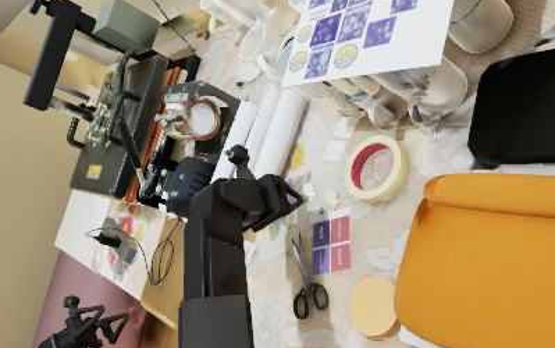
Tell me how far into the scene the masking tape roll at (399, 169) sits, measured from the camera. Measure in meters. 0.768 m.
From where this photo was taken, how far away is the black pouch at (554, 100)? Measure in meters. The depth is 0.627 m.
Which one is deeper in the image, the printed sheet at (374, 2) or the spot at (157, 274)? The spot at (157, 274), by depth.
Camera-to-black mug heat press at (198, 114) range? Measure in meters. It's roughly 1.150 m from the lens.
Please give distance of the black pouch at (554, 100) from the masking tape roll at (399, 169). Measure in meters. It comes to 0.217 m.
Give an estimate of the distance between the spot at (157, 274) and the spot at (281, 196). Measure in meters. About 0.601 m.
